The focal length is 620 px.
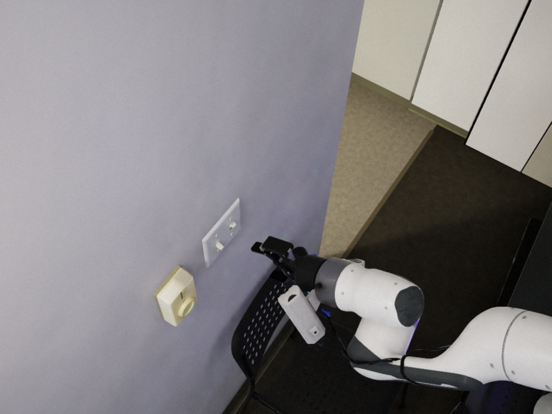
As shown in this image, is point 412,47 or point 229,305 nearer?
point 229,305

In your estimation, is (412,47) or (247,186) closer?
(247,186)

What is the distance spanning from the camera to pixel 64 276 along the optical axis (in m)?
0.806

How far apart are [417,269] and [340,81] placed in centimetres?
134.8

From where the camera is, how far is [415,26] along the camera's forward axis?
2.561 meters

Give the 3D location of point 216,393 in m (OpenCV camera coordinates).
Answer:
(-0.183, 0.575, 1.917)

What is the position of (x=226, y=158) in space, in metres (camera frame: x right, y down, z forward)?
(-0.085, -0.083, 1.062)

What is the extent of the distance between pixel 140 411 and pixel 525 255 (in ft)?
5.882

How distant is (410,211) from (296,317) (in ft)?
5.577

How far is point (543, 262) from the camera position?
1710mm

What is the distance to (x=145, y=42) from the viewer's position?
0.702 meters

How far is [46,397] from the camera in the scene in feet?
3.069

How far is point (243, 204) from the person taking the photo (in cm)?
125.9

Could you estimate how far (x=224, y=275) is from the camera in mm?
1384

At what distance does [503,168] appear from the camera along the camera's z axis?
111.70 inches

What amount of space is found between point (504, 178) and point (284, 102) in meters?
1.931

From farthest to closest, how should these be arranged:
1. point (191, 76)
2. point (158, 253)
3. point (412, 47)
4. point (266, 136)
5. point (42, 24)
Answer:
point (412, 47), point (266, 136), point (158, 253), point (191, 76), point (42, 24)
